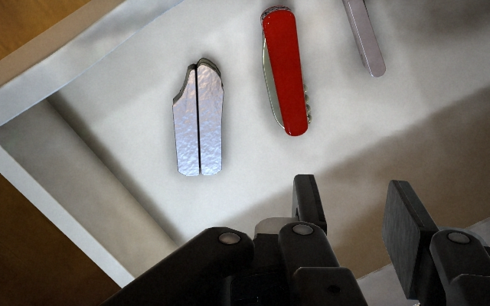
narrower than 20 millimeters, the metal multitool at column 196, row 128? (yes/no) no
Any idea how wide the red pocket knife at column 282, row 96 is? 25 millimeters
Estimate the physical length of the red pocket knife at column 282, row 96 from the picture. 90 millimeters
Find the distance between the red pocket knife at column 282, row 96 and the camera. 328 millimeters
